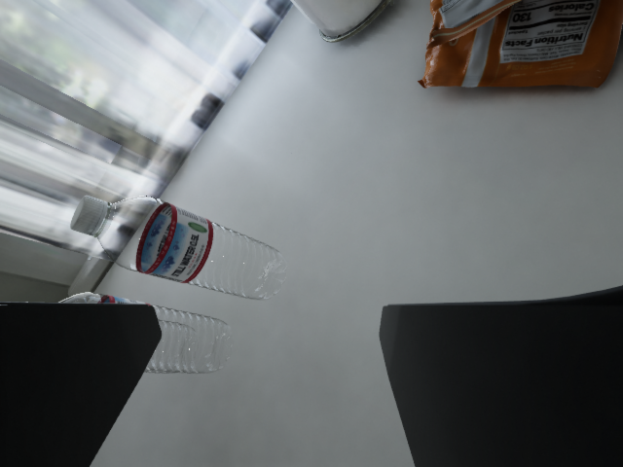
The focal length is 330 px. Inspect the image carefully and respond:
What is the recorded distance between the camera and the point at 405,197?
0.30m

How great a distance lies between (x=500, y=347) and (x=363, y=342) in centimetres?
25.0

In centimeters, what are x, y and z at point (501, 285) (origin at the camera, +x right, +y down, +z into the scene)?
(12.6, 3.4, 22.0)

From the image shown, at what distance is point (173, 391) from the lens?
1.435ft

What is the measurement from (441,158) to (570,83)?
95 mm

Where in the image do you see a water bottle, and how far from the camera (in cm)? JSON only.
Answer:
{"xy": [154, 240], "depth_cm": 26.0}

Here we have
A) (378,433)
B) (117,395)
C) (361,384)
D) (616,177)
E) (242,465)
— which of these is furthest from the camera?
(242,465)

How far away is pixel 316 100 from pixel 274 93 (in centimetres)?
11.9

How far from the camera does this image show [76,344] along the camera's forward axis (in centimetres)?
6.2

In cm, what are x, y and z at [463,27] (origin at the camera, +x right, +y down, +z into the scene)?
(10.5, -14.2, 23.0)

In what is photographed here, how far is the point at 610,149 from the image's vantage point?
206 mm

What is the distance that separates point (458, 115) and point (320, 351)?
24.0 cm

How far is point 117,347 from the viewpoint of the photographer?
0.07 metres

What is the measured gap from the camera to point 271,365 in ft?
1.10

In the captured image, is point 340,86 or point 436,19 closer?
point 436,19

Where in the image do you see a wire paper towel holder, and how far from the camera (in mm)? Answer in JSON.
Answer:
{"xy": [384, 4], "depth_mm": 390}

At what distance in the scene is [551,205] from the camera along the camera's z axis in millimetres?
217

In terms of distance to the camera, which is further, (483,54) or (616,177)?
(483,54)

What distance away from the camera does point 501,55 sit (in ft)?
0.86
